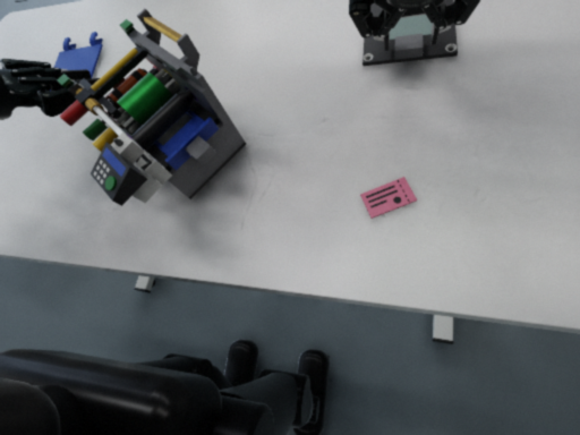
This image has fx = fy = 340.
The offset in depth of pixel [462, 344] relative to the black cylinder @ [167, 121] is 55.1 centimetres.
Relative to the camera, pixel [15, 171] sits at a depth of 60.7 centimetres.
In camera coordinates, pixel [148, 211] has a depth of 49.3 centimetres.
Of pixel [480, 241] and pixel [212, 205], the shallower in depth is pixel [480, 241].
Out of the keypad panel @ [139, 184] and pixel [156, 47], closest to the camera is the keypad panel @ [139, 184].
In terms of distance to the camera, between the ticket @ [377, 199] and pixel [359, 318] the larger belongs to pixel [359, 318].
